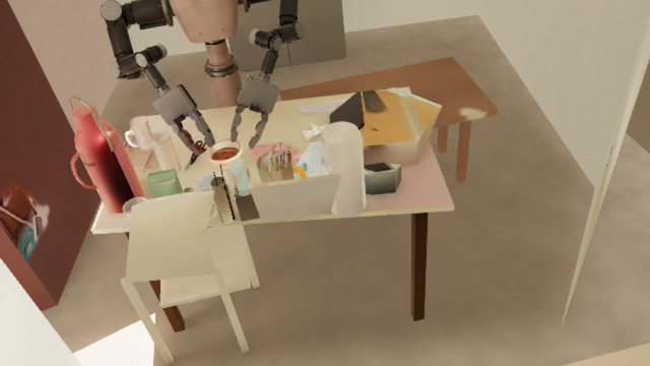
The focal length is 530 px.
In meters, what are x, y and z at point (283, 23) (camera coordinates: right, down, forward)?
(-0.178, -0.687, 2.295)

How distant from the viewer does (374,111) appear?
218.3 centimetres

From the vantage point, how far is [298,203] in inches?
70.61

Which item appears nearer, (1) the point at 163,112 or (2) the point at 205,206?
(2) the point at 205,206

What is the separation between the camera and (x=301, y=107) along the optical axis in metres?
2.441

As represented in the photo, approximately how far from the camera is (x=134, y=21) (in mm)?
2389

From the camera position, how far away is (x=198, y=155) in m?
2.256

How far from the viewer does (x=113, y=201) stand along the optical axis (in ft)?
6.542

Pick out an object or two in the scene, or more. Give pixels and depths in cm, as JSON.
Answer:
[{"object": "tall white cylinder", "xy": [338, 137], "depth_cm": 170.8}, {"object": "beige furniture", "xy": [189, 262], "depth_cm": 195.8}, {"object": "large red thermos", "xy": [91, 149], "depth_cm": 184.0}, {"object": "off-white rectangular board", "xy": [289, 196], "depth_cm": 172.7}, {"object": "brown cardboard box", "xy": [415, 124], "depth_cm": 211.4}]

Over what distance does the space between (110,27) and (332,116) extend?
101.7 cm

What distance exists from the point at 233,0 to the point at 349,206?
1116 millimetres

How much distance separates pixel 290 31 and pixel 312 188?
2.717ft

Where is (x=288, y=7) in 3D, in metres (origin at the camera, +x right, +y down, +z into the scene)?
(-0.156, -0.757, 2.295)

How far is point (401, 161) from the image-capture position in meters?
2.063

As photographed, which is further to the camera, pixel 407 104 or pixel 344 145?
pixel 407 104

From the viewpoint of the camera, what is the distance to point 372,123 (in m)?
2.127

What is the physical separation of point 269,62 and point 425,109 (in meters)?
0.686

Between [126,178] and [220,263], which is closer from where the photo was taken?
[126,178]
